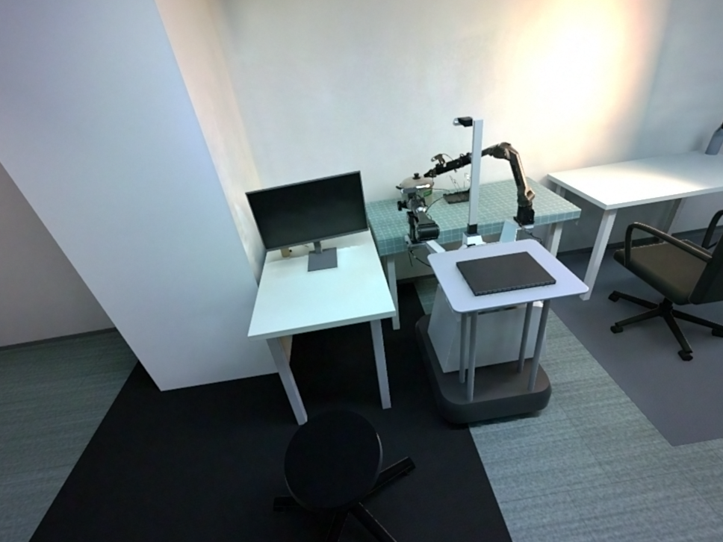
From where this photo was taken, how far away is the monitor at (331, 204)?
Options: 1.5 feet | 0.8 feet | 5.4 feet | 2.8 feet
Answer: 5.4 feet
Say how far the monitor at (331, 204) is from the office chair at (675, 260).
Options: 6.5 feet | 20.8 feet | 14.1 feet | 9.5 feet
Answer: 6.5 feet
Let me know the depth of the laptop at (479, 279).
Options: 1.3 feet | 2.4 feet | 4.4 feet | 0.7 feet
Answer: 4.4 feet
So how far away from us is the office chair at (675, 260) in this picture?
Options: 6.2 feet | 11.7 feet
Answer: 6.2 feet
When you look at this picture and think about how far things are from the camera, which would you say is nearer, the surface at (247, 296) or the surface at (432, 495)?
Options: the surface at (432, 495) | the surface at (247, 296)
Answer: the surface at (432, 495)
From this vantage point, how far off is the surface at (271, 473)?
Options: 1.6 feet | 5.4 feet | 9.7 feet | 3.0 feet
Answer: 5.4 feet
